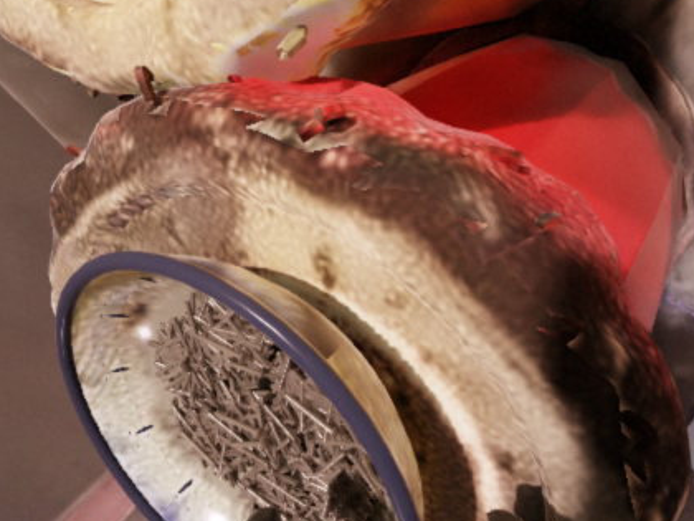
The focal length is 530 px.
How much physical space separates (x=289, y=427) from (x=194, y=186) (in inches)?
2.24

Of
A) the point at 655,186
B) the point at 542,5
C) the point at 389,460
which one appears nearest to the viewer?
the point at 389,460

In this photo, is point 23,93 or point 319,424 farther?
point 23,93

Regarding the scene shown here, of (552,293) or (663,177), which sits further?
(663,177)

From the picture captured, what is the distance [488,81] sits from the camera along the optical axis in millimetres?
192

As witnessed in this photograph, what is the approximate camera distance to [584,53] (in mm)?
255

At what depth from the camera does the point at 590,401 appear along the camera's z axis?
85 mm

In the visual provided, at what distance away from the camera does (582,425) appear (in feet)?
0.289

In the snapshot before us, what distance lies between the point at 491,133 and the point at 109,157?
0.335 ft

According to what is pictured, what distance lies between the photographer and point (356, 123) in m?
0.099

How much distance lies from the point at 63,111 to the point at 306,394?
258 mm

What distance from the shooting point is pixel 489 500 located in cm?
11.1

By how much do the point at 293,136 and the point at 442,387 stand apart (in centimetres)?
5.7

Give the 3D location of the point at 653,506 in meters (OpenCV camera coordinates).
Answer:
(0.053, 0.043, 0.090)

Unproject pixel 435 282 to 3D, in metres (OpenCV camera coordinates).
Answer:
(0.015, 0.004, 0.090)

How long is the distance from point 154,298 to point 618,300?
0.319 feet

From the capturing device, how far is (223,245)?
12.5 cm

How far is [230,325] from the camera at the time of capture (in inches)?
4.33

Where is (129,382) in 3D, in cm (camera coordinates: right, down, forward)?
(-5.7, 3.2, 14.2)

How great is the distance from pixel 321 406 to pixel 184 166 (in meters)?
0.057

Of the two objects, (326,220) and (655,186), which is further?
(655,186)

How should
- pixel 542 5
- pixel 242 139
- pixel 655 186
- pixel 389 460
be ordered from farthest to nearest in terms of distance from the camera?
pixel 542 5 > pixel 655 186 > pixel 242 139 > pixel 389 460

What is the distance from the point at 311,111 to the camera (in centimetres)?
10.3
